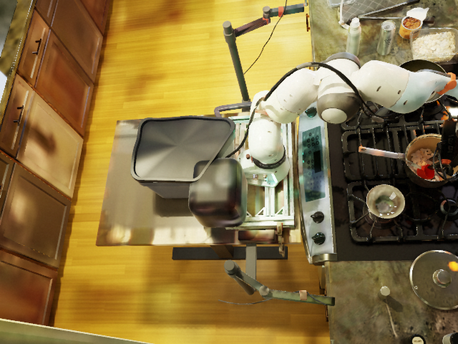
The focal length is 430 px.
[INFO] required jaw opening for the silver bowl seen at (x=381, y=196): 0.12 metres
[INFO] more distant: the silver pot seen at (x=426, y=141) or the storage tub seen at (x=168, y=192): the storage tub
